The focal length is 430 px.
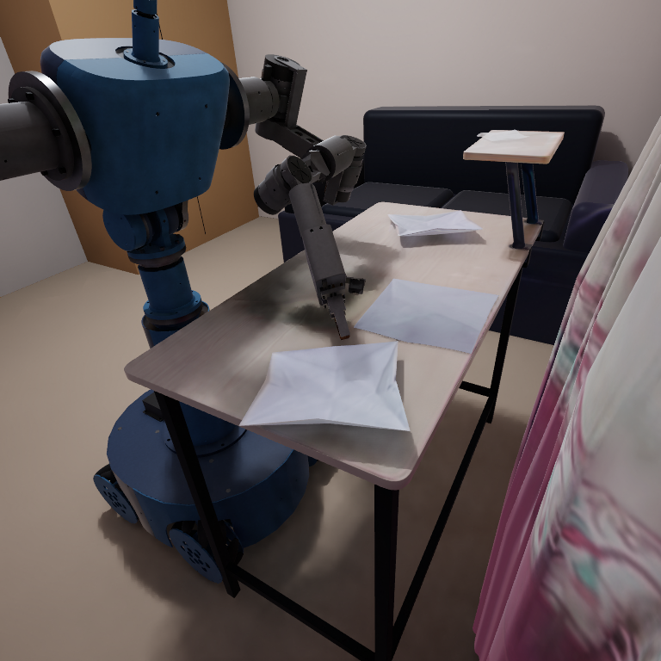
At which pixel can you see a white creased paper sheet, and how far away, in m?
(453, 318), 0.770 m

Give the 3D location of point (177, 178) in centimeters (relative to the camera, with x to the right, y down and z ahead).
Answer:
(-28.8, -28.6, 80.9)

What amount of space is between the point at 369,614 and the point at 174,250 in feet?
3.197

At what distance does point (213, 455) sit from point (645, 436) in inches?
42.07

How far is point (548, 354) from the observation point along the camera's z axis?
1878 millimetres

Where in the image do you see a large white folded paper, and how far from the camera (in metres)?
(353, 373), 0.647 metres

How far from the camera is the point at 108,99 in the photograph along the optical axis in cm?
62.9

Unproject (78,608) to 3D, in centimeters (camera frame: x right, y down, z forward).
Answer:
(-64.4, 71.0, 109.9)

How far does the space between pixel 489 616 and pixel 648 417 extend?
0.771 meters

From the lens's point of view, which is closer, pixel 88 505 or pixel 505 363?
pixel 88 505

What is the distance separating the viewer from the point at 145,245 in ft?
3.115

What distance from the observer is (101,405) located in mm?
1758

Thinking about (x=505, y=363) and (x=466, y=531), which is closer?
(x=466, y=531)

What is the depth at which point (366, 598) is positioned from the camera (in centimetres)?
107.8

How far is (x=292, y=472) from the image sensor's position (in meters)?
1.177

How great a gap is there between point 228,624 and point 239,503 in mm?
288

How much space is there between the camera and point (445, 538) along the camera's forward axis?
1199 millimetres

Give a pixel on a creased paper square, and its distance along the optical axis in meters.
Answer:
(446,222), 1.172 meters

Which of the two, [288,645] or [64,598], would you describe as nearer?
[288,645]

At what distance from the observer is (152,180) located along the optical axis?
76.4cm
